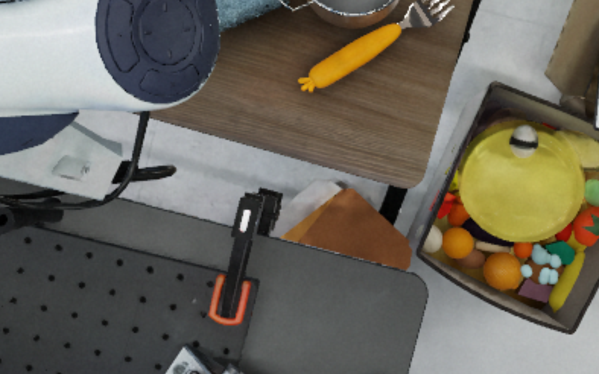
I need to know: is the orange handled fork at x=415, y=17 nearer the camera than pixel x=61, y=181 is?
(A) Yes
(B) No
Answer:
(B) No
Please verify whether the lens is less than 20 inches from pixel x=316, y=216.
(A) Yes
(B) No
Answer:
(B) No
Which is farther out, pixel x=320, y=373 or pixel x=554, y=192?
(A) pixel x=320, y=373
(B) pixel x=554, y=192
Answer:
(B) pixel x=554, y=192
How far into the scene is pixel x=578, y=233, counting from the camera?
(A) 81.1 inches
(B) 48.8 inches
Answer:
(B) 48.8 inches
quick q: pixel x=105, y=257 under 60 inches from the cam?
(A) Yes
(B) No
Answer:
(A) Yes
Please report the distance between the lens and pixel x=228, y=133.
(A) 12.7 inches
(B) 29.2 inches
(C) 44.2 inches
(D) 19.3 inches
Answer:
(B) 29.2 inches
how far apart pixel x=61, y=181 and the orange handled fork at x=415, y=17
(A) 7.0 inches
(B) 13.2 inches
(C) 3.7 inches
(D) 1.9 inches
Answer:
(B) 13.2 inches
